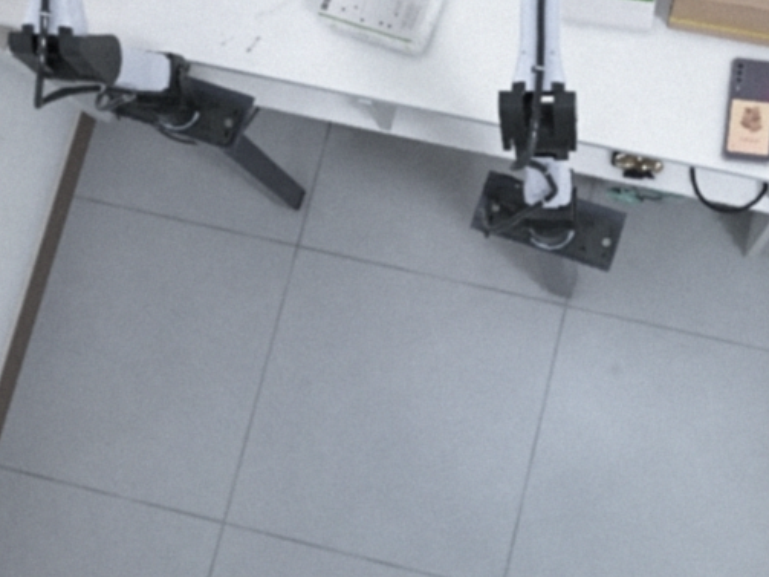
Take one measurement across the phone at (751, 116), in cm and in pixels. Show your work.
True size ≈ 16.7 cm
Edges: (746, 163), (758, 59)
Size in pixels = √((758 − 746)² + (163 − 59)²) = 105 px
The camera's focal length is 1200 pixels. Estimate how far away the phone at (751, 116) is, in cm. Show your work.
Depth = focal length × true size ÷ size in pixels = 1200 × 16.7 ÷ 105 = 190.9 cm
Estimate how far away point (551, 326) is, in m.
2.514
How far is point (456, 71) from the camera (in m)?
1.903
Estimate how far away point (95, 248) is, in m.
2.618
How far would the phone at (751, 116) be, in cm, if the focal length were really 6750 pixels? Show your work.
Depth = focal length × true size ÷ size in pixels = 6750 × 16.7 ÷ 105 = 1073.6 cm
